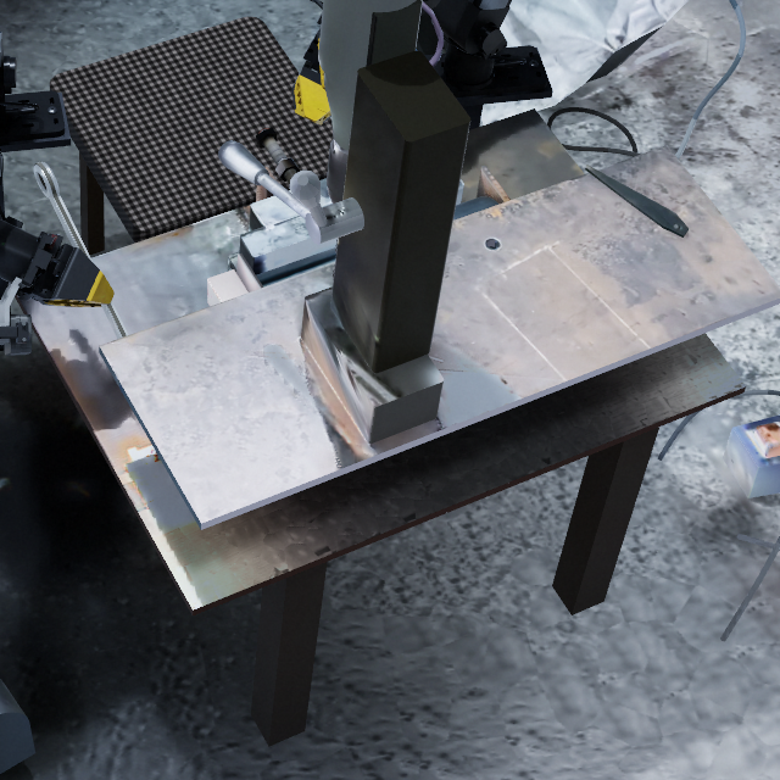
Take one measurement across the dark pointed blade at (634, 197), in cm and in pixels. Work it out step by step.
Real size: about 14.4 cm
Edge pixels: (586, 165), (687, 232)
Size in pixels = sqrt((687 - 586)^2 + (232 - 165)^2) = 121 px
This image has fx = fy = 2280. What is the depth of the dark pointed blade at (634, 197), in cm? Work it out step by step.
Distance = focal length * real size / size in pixels = 2280 * 14.4 / 121 = 271.3 cm
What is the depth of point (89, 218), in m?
3.189
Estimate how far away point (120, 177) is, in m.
2.918
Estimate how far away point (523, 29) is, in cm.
343.1
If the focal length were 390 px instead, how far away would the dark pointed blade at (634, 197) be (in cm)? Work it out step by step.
Distance = focal length * real size / size in pixels = 390 * 14.4 / 121 = 46.4 cm
